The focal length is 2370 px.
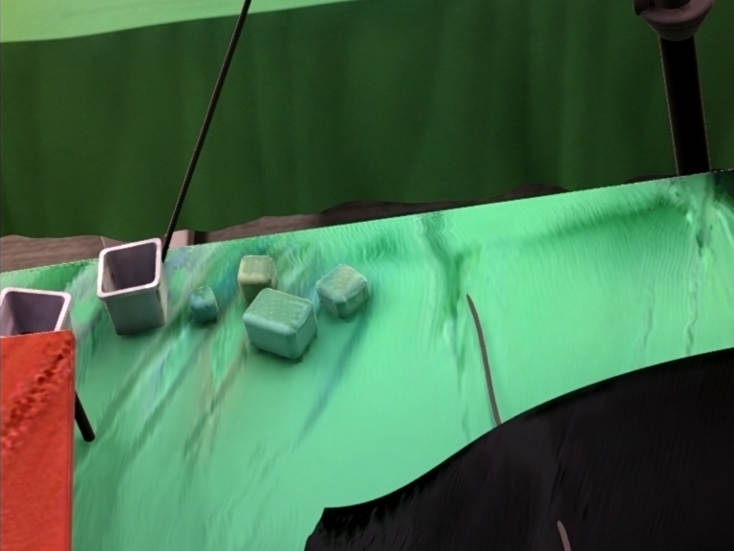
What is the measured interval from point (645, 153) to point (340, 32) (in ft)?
1.01

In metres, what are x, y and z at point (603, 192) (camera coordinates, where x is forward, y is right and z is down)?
(1.709, 0.170, -0.060)

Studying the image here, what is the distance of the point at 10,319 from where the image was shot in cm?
169.8

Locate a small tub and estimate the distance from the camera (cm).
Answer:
(136,283), 171.9 cm

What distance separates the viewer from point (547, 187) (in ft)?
9.34

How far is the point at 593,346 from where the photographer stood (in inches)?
63.30

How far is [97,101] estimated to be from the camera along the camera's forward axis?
2137 millimetres

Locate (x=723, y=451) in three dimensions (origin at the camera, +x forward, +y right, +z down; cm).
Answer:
(150.4, 22.6, 11.2)

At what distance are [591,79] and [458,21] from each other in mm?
134

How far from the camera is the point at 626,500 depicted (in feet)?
4.90

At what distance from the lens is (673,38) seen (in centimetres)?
160.7

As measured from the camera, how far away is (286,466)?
1591 mm

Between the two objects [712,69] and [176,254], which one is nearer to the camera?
[176,254]

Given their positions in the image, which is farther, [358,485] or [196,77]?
[196,77]

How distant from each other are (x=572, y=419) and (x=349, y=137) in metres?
0.68

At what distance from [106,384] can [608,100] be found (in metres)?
0.64

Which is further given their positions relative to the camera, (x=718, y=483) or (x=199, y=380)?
(x=199, y=380)

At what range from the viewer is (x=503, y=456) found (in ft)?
5.03

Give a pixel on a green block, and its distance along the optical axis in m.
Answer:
[274,318], 1.639 m
